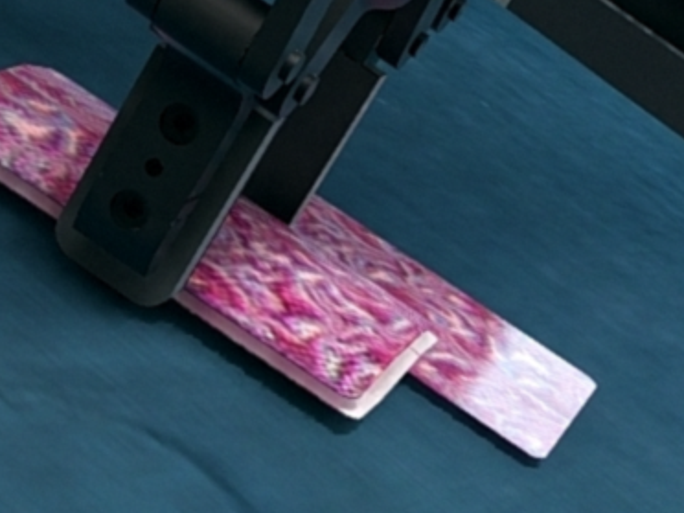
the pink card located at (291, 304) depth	35.7 cm.
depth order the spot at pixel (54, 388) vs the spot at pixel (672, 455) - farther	The spot at pixel (672, 455).
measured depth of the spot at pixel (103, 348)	32.7 cm.
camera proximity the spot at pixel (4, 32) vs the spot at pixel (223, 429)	The spot at pixel (223, 429).
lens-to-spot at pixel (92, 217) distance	33.5 cm.
